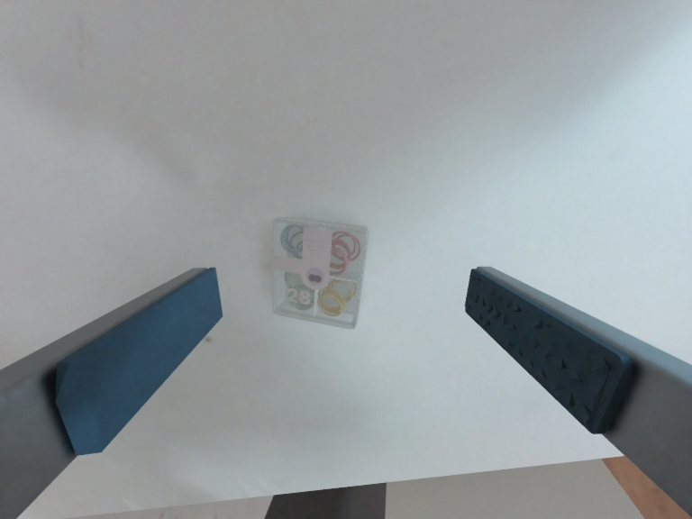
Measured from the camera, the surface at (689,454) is 1.5in away.
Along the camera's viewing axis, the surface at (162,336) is 2.5in out.
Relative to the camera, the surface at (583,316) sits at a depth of 2.3in.
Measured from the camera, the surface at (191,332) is 3.0in away.
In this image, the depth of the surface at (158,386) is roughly 2.4in.
